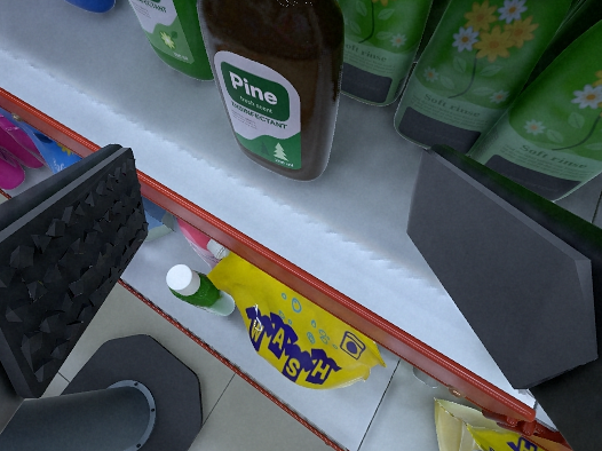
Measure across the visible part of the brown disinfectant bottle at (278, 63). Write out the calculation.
True size ≈ 6.8 cm
Edge pixels: (208, 58), (342, 69)
Size in the image = √((342 − 208)² + (69 − 58)²) = 134 px
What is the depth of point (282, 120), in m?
0.18
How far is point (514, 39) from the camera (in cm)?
16.4
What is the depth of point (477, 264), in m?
0.06
